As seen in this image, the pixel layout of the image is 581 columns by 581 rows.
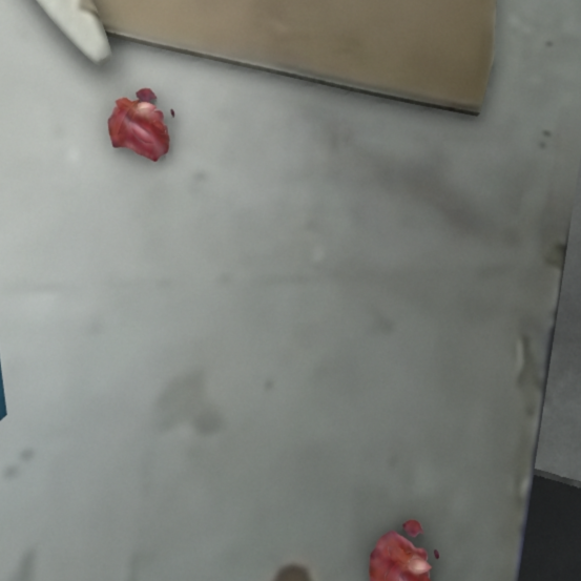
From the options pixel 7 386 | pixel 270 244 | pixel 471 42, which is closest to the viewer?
pixel 7 386

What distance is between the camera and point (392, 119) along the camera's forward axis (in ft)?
0.718

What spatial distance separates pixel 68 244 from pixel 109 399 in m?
0.051

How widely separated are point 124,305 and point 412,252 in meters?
0.100

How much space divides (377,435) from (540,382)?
63mm

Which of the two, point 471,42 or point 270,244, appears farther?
point 471,42

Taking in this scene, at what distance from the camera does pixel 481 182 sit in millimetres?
220

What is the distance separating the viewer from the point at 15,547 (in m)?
0.174

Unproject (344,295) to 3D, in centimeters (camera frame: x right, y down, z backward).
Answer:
(1.8, 0.2, -20.3)

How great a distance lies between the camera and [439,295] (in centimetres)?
20.9

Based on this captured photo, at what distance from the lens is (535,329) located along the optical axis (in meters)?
0.213

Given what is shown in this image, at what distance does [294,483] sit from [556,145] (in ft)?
0.528

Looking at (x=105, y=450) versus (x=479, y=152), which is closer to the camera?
(x=105, y=450)

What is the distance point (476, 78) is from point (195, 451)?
0.556 feet

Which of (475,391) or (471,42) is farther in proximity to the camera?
(471,42)

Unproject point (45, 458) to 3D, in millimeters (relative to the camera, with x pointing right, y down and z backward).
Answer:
(-72, 50, -179)

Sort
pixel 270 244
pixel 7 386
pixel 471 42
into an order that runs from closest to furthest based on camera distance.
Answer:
1. pixel 7 386
2. pixel 270 244
3. pixel 471 42

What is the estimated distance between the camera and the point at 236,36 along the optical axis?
0.211 m

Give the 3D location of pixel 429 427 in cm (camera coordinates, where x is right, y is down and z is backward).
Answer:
(4.7, 4.6, -20.0)

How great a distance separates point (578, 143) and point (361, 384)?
0.428 feet

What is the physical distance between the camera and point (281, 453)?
7.50 inches

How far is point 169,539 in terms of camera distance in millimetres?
181

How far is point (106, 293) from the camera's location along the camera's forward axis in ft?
0.626
